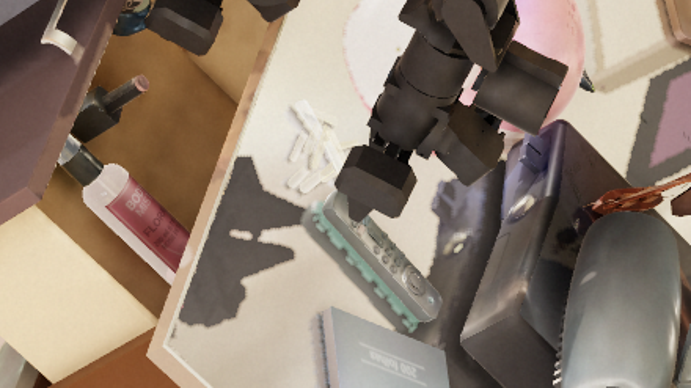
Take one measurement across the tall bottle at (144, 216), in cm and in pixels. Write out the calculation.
Physical size ~ 4.6 cm
Edges: (123, 240), (158, 202)
Apparent size = sqrt((158 - 123)**2 + (240 - 202)**2) = 52 px
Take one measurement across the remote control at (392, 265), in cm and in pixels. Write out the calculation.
Physical size ~ 14.7 cm
Edges: (328, 195), (437, 315)
Apparent size = sqrt((437 - 328)**2 + (315 - 195)**2) = 162 px
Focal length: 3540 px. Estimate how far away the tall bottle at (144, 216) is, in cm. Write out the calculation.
Distance from the camera = focal length * physical size / apparent size = 3540 * 4.6 / 52 = 313.2 cm
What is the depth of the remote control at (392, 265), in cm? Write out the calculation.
Distance from the camera = focal length * physical size / apparent size = 3540 * 14.7 / 162 = 321.2 cm
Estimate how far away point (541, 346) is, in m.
3.109
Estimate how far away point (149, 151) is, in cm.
327.4
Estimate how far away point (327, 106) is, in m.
3.173
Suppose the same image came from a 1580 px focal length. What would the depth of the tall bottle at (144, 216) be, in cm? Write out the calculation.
Distance from the camera = focal length * physical size / apparent size = 1580 * 4.6 / 52 = 139.8 cm
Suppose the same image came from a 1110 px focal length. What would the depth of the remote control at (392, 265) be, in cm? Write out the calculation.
Distance from the camera = focal length * physical size / apparent size = 1110 * 14.7 / 162 = 100.7 cm
